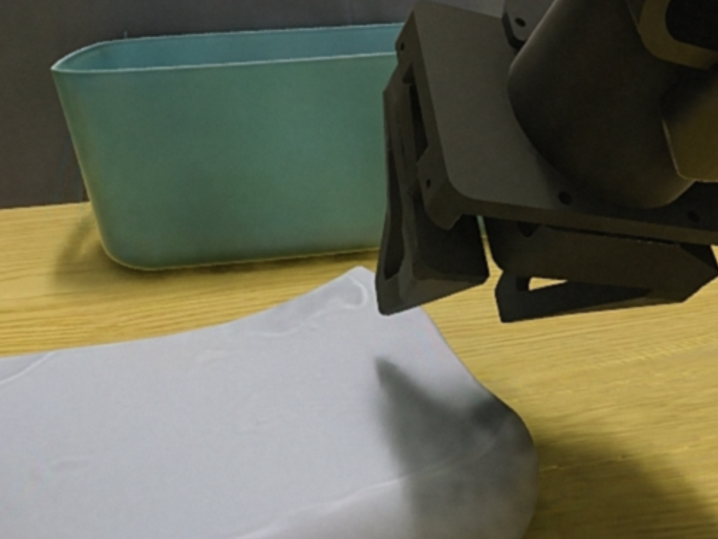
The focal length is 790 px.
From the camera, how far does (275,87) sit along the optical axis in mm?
429

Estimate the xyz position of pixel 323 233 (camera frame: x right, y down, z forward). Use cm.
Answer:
(-2.0, -2.1, 46.6)

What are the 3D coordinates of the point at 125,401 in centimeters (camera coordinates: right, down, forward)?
(-8.0, 4.5, 28.2)

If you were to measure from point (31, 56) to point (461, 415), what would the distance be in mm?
493

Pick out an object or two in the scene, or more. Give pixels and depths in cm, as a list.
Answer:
- teal plastic bin (245, 182): 44.9 cm

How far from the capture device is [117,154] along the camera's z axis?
43.8cm

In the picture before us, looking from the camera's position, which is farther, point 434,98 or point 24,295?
point 24,295

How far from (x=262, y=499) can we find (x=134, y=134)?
0.271 m

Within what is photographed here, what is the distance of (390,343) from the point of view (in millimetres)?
295

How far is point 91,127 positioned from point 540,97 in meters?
0.314

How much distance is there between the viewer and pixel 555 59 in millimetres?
178

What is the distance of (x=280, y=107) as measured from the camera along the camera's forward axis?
0.434 meters

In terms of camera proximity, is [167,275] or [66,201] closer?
[167,275]

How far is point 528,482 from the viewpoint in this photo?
22.4cm

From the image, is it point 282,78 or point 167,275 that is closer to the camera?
point 282,78

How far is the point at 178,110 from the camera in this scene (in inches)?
16.91

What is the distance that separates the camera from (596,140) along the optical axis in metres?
0.177

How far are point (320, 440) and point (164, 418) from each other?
5.9 centimetres
